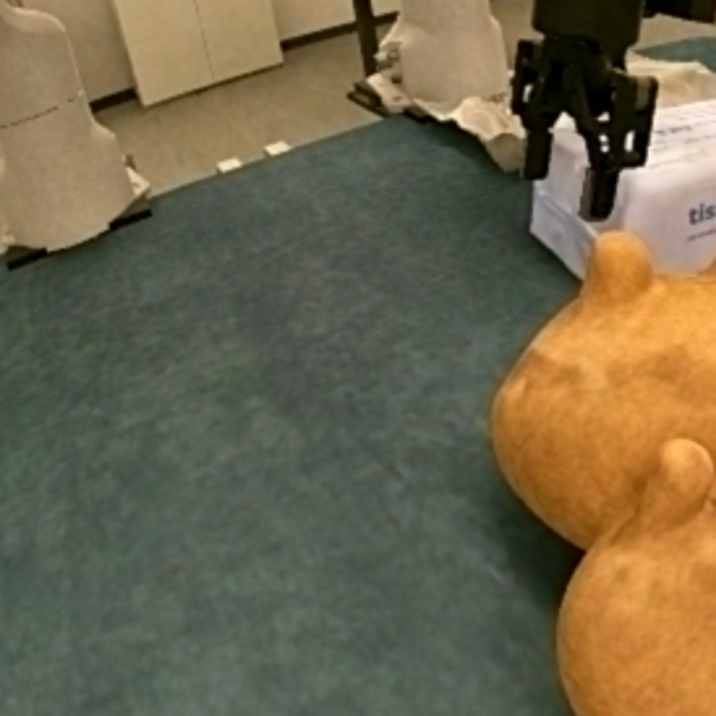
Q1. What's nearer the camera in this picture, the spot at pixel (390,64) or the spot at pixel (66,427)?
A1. the spot at pixel (66,427)

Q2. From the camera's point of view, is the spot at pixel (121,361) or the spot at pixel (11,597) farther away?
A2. the spot at pixel (121,361)

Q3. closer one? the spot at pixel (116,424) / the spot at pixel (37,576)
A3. the spot at pixel (37,576)

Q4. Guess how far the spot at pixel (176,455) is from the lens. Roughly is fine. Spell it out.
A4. sixteen inches

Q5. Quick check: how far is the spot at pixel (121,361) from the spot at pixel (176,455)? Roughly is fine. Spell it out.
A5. five inches

